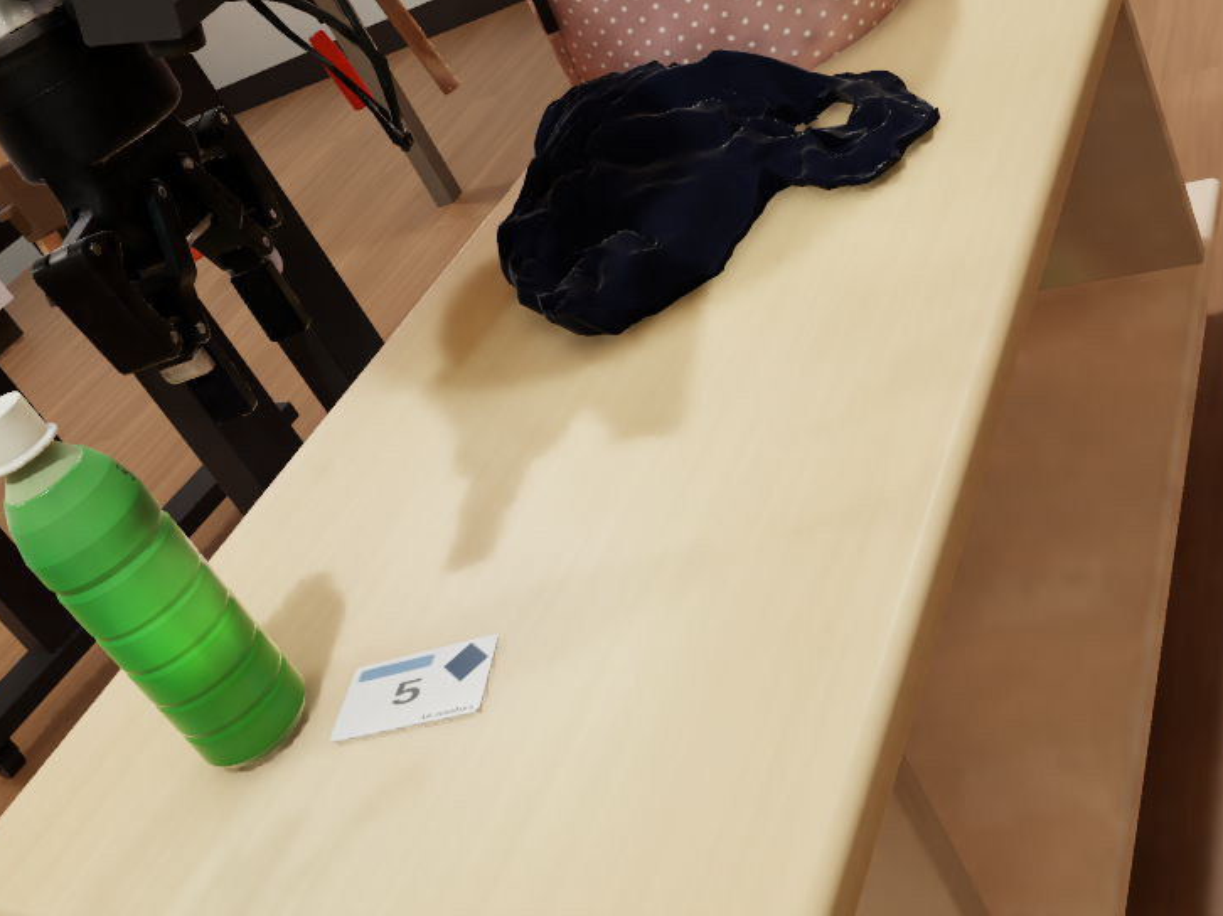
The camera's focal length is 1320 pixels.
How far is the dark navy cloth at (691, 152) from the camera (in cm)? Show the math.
Real size ≈ 27.5 cm
Edge pixels: (502, 270), (820, 73)
Size in the image = √((820 − 502)² + (270 − 73)²) = 374 px
Depth = focal length × real size ÷ size in the image = 1320 × 27.5 ÷ 374 = 97.1 cm
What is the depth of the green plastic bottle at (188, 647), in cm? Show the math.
Real size ≈ 18.4 cm
Edge pixels: (31, 459), (274, 750)
Size in the image = √((274 − 31)² + (750 − 459)²) = 379 px
Depth = focal length × real size ÷ size in the image = 1320 × 18.4 ÷ 379 = 64.1 cm
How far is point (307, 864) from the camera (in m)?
0.57
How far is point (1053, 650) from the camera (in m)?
0.88
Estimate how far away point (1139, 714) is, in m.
0.81
